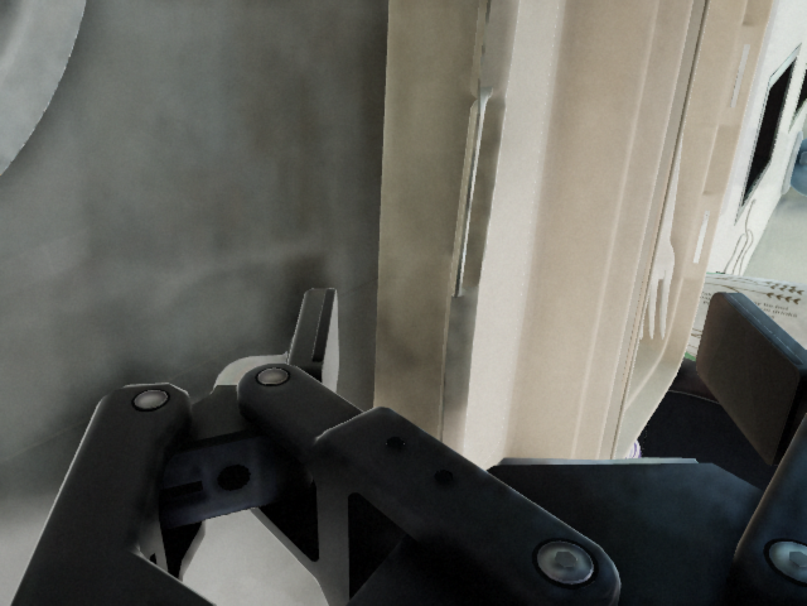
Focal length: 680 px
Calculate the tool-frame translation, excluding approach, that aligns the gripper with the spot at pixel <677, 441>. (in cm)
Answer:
18.0 right and 23.7 down
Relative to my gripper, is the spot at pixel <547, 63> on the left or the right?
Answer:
right
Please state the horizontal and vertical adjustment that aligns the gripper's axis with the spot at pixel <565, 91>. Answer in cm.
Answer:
2.5 right and 4.0 up
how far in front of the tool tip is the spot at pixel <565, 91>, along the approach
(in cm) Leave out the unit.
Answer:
6.9
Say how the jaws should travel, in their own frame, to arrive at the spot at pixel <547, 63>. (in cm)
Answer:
1.5 right, 5.1 up and 5.1 forward
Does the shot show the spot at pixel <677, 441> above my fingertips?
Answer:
No.
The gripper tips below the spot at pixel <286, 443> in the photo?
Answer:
No.
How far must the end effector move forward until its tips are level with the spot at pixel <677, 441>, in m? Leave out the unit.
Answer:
0.254
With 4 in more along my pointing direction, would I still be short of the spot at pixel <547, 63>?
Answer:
No.
